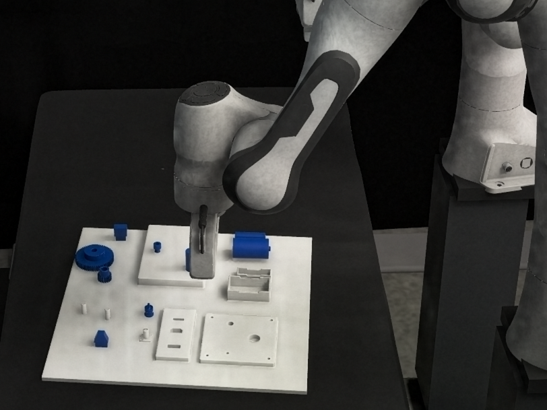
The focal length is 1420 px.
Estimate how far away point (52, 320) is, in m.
2.18
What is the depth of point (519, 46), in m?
2.27
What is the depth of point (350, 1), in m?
1.79
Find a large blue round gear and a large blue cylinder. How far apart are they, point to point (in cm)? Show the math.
Large blue round gear: pixel (83, 257), depth ≈ 229.0 cm
Large blue cylinder: pixel (247, 245), depth ≈ 228.2 cm
Offset in the image plane ≈ 26.6 cm
Depth offset = 229.0 − 228.2 = 0.8 cm
Total distance = √(offset in the image plane² + depth offset²) = √(26.6² + 0.8²) = 26.6 cm
